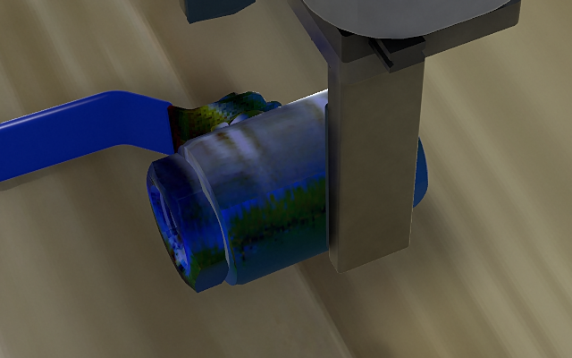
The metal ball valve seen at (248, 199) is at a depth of 368mm.
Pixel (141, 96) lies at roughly 414mm from the camera.
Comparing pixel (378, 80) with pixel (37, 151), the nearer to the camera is pixel (378, 80).
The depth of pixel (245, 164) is 371mm.
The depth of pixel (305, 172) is 372mm.
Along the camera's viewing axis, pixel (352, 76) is 268mm out.
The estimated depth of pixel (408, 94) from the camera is 311mm.
